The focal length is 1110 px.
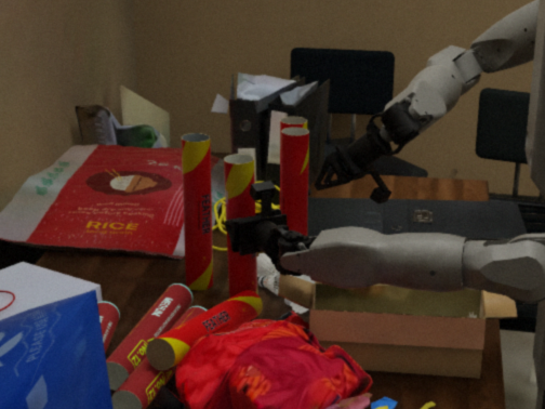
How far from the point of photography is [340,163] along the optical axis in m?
2.205

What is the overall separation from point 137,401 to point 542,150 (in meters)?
0.871

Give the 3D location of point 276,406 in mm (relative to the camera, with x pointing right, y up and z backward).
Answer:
(7, -341, -1872)

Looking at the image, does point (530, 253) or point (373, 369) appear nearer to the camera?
point (530, 253)

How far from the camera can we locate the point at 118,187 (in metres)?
2.873

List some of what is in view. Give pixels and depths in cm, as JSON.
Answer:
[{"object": "red rice sack", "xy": [97, 185], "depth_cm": 290.5}]

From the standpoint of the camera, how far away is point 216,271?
2.501 m

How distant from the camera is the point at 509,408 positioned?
3.353 metres

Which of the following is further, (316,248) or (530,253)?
(316,248)

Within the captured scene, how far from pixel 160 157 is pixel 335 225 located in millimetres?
625

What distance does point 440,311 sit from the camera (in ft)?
7.068

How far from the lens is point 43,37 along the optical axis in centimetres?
340.2

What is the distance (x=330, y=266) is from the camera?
1990 mm

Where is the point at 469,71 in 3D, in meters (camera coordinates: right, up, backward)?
(0.445, 0.298, -2.492)

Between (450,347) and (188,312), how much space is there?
1.691ft

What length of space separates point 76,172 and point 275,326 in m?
1.149

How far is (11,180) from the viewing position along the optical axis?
3200 mm
